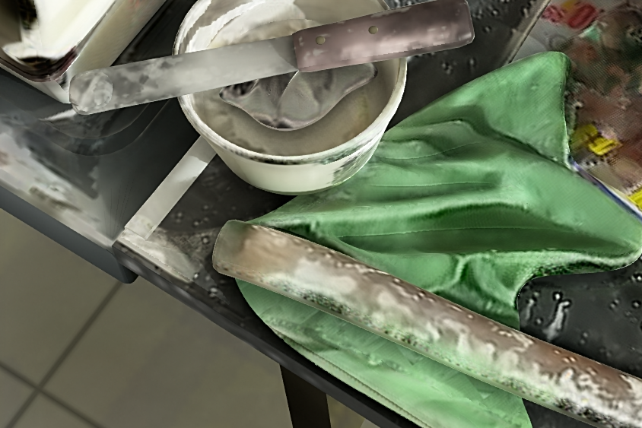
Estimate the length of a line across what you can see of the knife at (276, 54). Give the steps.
Physical size ~ 20.1 cm
Endpoints: (69, 93), (471, 19)
Size in the image = sqrt((471 - 69)**2 + (93 - 19)**2) = 409 px
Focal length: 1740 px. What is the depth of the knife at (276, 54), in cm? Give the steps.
Distance = focal length * physical size / size in the image = 1740 * 20.1 / 409 = 85.5 cm
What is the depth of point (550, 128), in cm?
90.3
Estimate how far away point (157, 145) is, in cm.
93.2
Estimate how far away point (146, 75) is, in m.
0.859
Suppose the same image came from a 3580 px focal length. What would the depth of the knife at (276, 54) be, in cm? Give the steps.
Distance = focal length * physical size / size in the image = 3580 * 20.1 / 409 = 175.9 cm
